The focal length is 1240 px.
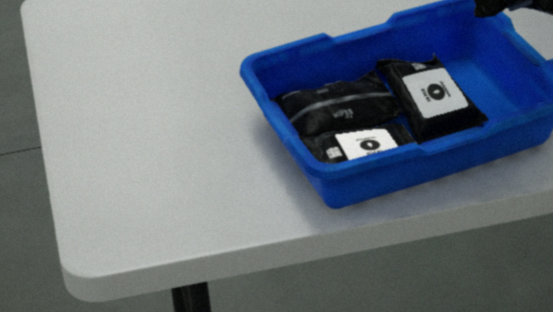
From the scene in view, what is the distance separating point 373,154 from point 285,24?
0.394 metres

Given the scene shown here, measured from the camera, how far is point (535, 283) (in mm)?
2282

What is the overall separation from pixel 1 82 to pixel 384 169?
5.779ft

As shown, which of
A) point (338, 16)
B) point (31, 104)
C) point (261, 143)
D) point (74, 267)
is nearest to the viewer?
point (74, 267)

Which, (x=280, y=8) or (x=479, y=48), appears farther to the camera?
(x=280, y=8)

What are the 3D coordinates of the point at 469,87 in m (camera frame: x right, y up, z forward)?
(0.230, 0.082, 1.486)

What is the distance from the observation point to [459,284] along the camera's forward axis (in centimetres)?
229.2

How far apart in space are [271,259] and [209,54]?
364mm

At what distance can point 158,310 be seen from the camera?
2286mm

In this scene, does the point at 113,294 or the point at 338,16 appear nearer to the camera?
the point at 113,294

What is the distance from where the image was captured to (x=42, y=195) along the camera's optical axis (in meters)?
2.560

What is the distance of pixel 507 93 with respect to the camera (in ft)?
4.798

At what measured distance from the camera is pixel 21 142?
2.703 meters

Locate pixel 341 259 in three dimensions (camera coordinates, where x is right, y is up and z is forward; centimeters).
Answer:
(12.4, -19.6, 236.1)

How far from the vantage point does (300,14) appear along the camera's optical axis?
1.638 m

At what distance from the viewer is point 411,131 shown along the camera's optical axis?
141.3 centimetres

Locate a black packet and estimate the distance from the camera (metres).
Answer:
(436, 99), 1.419 metres

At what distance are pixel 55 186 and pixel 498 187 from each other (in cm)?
49.0
